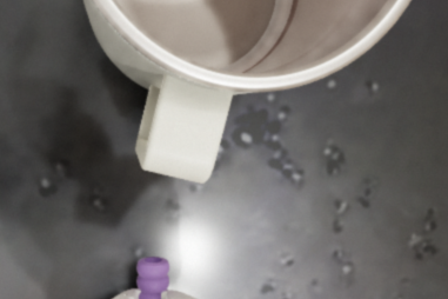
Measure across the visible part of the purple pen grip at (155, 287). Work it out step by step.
Real size ≈ 1.2 cm
Edges: (139, 287), (167, 287)
Apparent size = 167 - 139 = 28 px
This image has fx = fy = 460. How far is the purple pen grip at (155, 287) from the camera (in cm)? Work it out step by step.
Distance from the camera = focal length · real size / apparent size = 460 · 1.2 / 28 = 19.7 cm
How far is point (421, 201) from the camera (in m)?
0.224
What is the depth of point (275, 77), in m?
0.106
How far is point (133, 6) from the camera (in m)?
0.184
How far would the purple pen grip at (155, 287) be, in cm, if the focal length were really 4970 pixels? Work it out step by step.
Distance from the camera = focal length · real size / apparent size = 4970 · 1.2 / 28 = 213.0 cm
